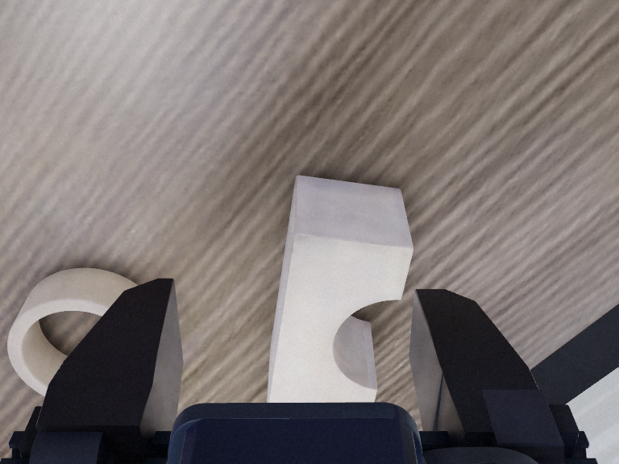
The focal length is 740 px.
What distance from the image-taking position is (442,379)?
0.133 meters

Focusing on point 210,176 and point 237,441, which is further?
point 210,176

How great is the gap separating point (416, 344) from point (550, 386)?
17.87 inches

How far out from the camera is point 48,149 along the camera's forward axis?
194 mm

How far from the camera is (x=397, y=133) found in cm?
19.2

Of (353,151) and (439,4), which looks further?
(353,151)

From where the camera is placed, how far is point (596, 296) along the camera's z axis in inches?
8.64

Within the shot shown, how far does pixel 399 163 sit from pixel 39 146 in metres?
0.095

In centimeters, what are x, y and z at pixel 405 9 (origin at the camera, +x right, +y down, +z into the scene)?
(2.3, -5.2, 17.5)

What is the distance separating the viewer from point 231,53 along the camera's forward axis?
7.11 inches

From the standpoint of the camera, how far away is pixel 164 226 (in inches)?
8.15

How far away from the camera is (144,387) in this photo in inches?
5.00

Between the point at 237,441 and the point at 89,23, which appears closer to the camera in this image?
the point at 237,441

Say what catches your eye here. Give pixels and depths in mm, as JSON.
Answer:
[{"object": "wooden block", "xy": [335, 265], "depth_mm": 178}]

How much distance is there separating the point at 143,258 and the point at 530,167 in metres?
0.110

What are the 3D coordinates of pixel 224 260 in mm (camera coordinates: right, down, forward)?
(-24, 8, 213)

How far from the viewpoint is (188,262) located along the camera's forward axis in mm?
213

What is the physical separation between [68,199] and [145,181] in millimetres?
22
